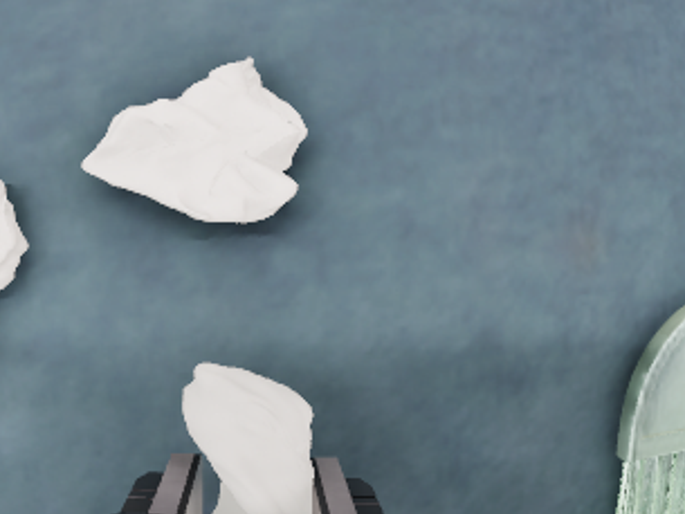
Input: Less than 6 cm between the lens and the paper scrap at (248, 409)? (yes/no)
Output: no
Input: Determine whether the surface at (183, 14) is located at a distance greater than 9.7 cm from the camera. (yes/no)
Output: yes
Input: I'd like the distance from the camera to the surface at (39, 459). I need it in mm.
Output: around 179 mm
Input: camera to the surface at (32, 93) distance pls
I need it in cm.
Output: around 17.0 cm
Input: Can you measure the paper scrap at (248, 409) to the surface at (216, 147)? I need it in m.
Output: around 0.064 m
